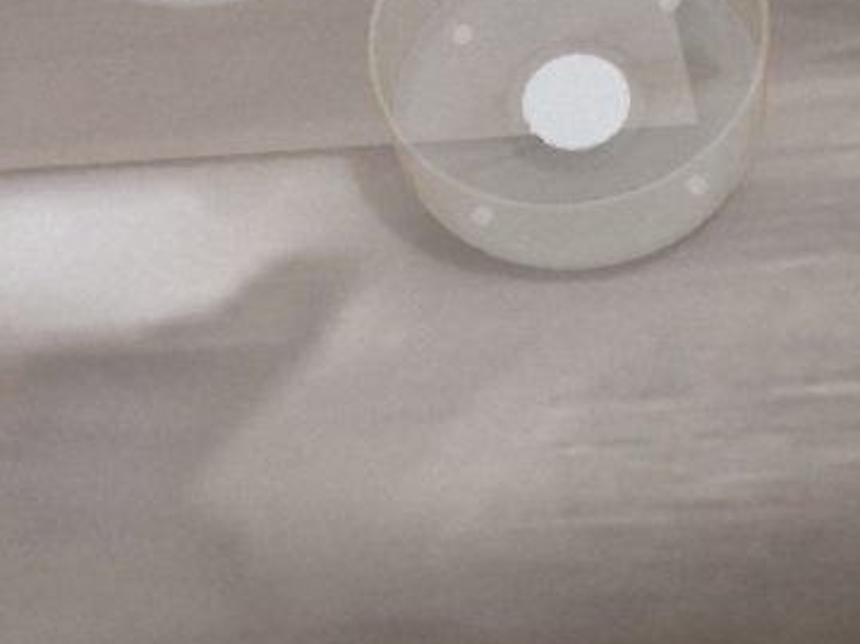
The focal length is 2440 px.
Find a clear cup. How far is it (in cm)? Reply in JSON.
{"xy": [578, 96], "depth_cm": 23.7}
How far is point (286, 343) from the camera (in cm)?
23.8
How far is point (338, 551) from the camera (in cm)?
22.8
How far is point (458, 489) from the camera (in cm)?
22.8
